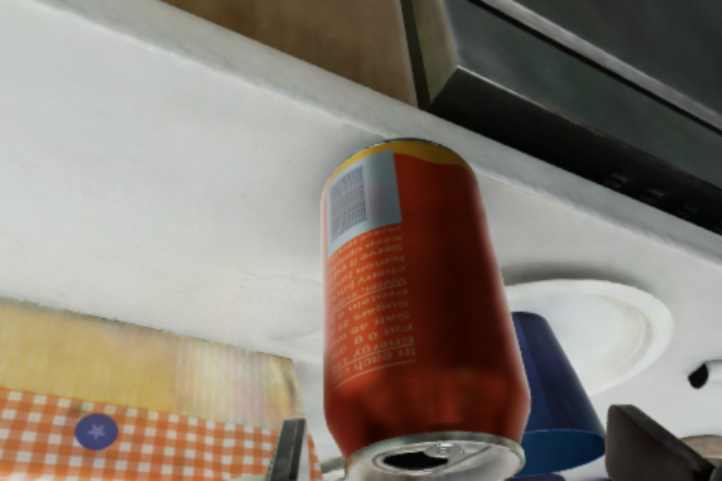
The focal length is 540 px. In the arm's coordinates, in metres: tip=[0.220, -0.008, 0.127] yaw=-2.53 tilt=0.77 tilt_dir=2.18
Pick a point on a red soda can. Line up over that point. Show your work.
Red soda can: pixel (402, 231)
Spot straight below the gripper: (417, 212)
Error right in the picture ≈ -0.010 m
Error up in the picture ≈ 0.027 m (measured parallel to the ground, though from here the point appears below the landing spot)
Picture right, in the arm's axes = (cos(yaw), sin(yaw)) = (cos(-2.53), sin(-2.53)) = (-0.819, -0.574)
Picture up, in the arm's axes = (-sin(yaw), cos(yaw)) = (0.574, -0.819)
Move = error right × picture right + error up × picture up = -0.010 × (-0.819, -0.574) + 0.027 × (0.574, -0.819) = (0.024, -0.016) m
Goal = tip + move = (0.220, -0.008) + (0.024, -0.016) = (0.244, -0.024) m
Distance to move = √(0.024² + (-0.016)²) = 0.029 m
Already lined up (within 0.02 m)? 0.029 ≥ 0.02, so no
